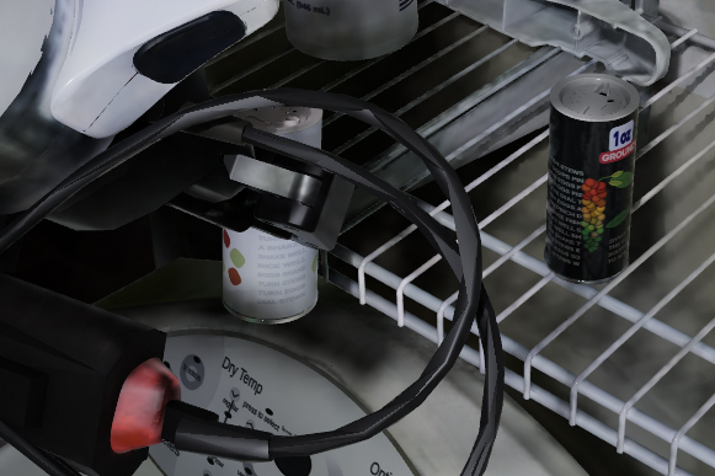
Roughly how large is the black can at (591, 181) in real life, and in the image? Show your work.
Physical span: about 9.9 cm
Opposite edges: (588, 285), (595, 74)
Apparent span = sqrt((595 - 588)^2 + (285 - 74)^2) = 211 px
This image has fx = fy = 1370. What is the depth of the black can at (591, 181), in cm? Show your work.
Depth = focal length * physical span / apparent span = 1370 * 9.9 / 211 = 64.3 cm
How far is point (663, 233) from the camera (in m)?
0.98
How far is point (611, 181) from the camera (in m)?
0.61
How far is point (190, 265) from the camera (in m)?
1.00
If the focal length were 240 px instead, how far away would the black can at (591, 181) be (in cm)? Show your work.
Depth = focal length * physical span / apparent span = 240 * 9.9 / 211 = 11.3 cm
